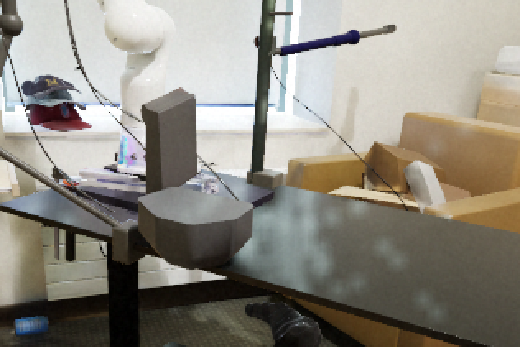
Grasp planning: width of the grey faceted block at pixel column 178, row 227? Report lengths in m. No need to be exact. Answer: 0.2 metres
Checking: how far is the dark navy cap at pixel column 35, row 86 from my camera right now? Report lengths in m. No need to be exact. Answer: 1.9 metres
Please compare the grey upright block at pixel column 180, row 155 and the dark crumpled cloth and say which is nearer to the camera. Answer: the grey upright block
